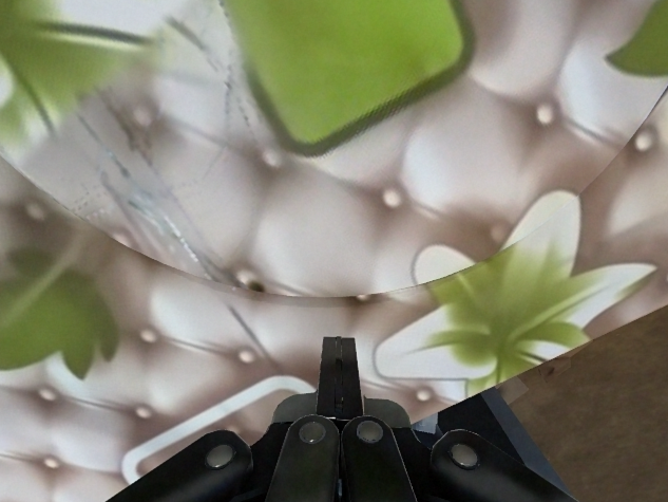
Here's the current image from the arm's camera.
Prompt: is point 318,3 closer than 220 millimeters to the camera
A. No
B. Yes
Response: B. Yes

Prompt: Do you think point 482,235 or point 406,389 is closer to the camera?
A. point 482,235
B. point 406,389
Response: A. point 482,235

Prompt: Which object has the greater depth, point 491,33 or point 425,297?
A. point 425,297
B. point 491,33
Response: A. point 425,297

